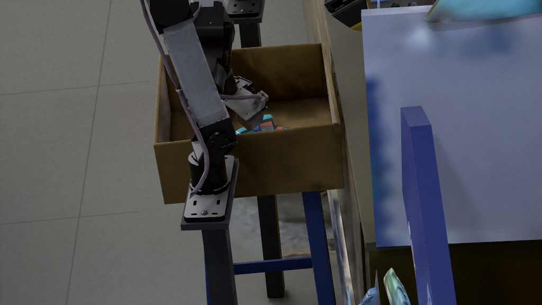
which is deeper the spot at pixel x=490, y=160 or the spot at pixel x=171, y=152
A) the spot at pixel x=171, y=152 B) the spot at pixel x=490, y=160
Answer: A) the spot at pixel x=171, y=152
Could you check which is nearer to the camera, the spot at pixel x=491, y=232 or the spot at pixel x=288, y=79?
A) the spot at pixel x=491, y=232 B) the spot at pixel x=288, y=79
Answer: A) the spot at pixel x=491, y=232
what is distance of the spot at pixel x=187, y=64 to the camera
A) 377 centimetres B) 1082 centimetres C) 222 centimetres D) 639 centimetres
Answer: C) 222 centimetres
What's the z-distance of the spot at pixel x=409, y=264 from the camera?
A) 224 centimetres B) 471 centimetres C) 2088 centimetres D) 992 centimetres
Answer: A) 224 centimetres
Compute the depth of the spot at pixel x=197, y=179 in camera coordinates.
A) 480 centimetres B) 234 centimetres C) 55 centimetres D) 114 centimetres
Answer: B) 234 centimetres
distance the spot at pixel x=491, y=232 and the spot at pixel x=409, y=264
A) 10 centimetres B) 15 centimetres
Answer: B) 15 centimetres
